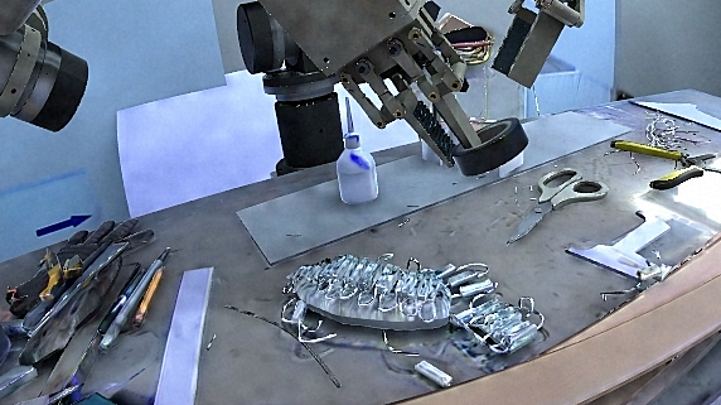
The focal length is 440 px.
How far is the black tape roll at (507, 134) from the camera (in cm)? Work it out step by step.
True size ≈ 5.7 cm
Edge pixels: (456, 164), (524, 130)
Apparent size = √((524 − 456)² + (164 − 130)²) = 76 px
Distance = focal length × true size / apparent size = 440 × 5.7 / 76 = 33.0 cm
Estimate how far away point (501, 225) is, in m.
0.42
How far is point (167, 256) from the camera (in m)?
0.43
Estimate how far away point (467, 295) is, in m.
0.33
